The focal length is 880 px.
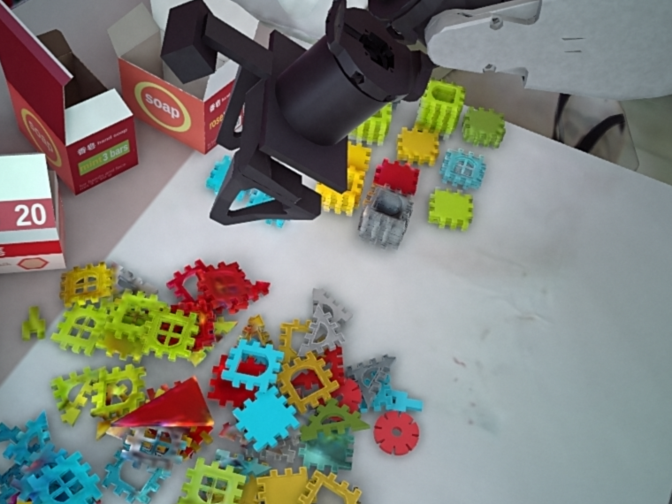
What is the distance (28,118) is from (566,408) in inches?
25.94

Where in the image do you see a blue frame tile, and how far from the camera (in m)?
(241, 349), 0.862 m

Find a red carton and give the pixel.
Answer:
(67, 122)

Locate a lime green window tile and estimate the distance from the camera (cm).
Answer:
(161, 316), 86.5 cm

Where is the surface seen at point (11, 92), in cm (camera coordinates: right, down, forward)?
(-36.3, -17.8, 98.0)

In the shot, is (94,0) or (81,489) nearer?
(81,489)

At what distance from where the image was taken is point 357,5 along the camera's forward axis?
1.169 meters

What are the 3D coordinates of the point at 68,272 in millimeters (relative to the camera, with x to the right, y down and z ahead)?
(-278, 21, 917)

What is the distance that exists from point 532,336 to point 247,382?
31.4 cm

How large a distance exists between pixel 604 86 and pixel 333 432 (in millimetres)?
474

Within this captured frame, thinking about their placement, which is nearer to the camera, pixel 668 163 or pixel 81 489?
pixel 81 489

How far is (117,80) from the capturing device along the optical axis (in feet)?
3.607

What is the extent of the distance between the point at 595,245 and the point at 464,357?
233 millimetres

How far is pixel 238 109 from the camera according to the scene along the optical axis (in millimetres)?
613

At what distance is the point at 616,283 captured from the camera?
992 millimetres

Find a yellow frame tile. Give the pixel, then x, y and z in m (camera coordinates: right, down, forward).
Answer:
(281,376), at (-0.053, 0.120, 0.856)

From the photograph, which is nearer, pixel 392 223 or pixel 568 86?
pixel 568 86

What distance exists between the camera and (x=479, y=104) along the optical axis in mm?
1440

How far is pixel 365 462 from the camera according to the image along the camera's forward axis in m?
0.836

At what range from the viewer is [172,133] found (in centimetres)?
104.7

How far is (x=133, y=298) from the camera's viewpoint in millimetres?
880
